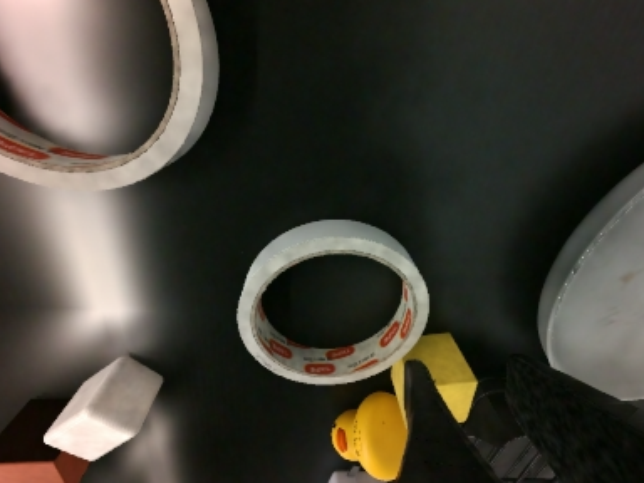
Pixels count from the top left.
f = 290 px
### I'm wondering how far the spot at 532,450 is from the white cube at 123,413.
A. 288 mm B. 569 mm
A

### For this image, is the white cube at 123,413 less than 300 mm away from the camera?
A. Yes B. No
A

### Distance, the spot at 378,356 to the spot at 517,371?
A. 46 mm B. 29 mm C. 72 mm
C

### Judging from the image, how far is the spot at 535,337 from the spot at 550,280?
A. 61 mm B. 106 mm C. 183 mm D. 36 mm
A

### Tell me: the spot at 634,195 or the spot at 532,450, which is nearer the camera?
A. the spot at 634,195 B. the spot at 532,450
A

